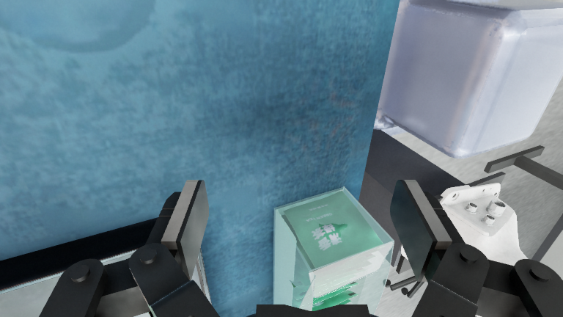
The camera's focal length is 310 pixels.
the clear box at (299,249) forward separation from fingertips along the tool axis ... 88 mm
range to the green tea sachet at (335,233) from gripper tips ... 189 mm
the spot at pixel (17,197) lateral position vs fingertips ... left: 204 mm
